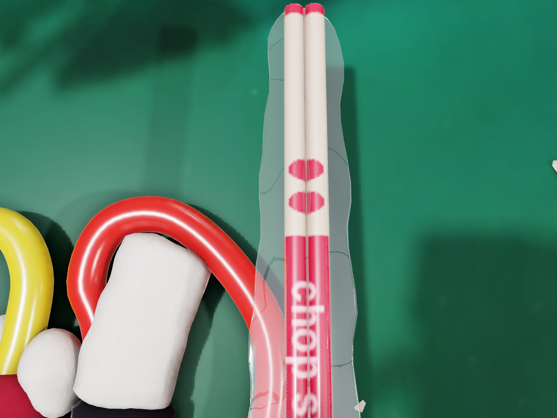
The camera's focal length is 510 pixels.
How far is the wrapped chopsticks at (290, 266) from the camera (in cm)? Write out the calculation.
True size: about 1.9 cm
Endpoints: (255, 266), (351, 266)
Size in the image = 351 - 255 = 96 px
Depth = focal length * true size / size in the image = 510 * 1.9 / 96 = 10.1 cm
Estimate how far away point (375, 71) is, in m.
0.153
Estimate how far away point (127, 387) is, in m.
0.119
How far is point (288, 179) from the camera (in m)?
0.107
